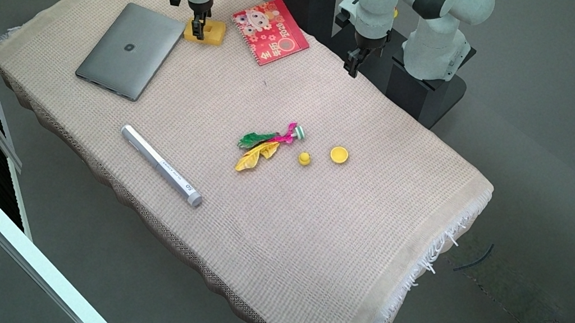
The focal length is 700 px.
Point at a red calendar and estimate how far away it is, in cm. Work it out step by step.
Pixel: (267, 42)
Endpoints: (246, 45), (293, 18)
Apparent size = √((293 - 246)² + (45 - 18)²) = 54 px
Actual size ≈ 18.0 cm
Distance = focal length · actual size / apparent size = 700 · 18.0 / 54 = 233.3 cm
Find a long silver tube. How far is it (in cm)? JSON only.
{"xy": [187, 194], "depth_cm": 188.4}
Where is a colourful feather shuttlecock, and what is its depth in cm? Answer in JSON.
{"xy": [265, 148], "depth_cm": 197.2}
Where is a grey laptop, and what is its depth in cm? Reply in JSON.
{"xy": [138, 56], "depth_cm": 211.5}
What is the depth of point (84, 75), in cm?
208.0
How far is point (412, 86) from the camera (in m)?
2.15
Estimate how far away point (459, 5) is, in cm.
178.8
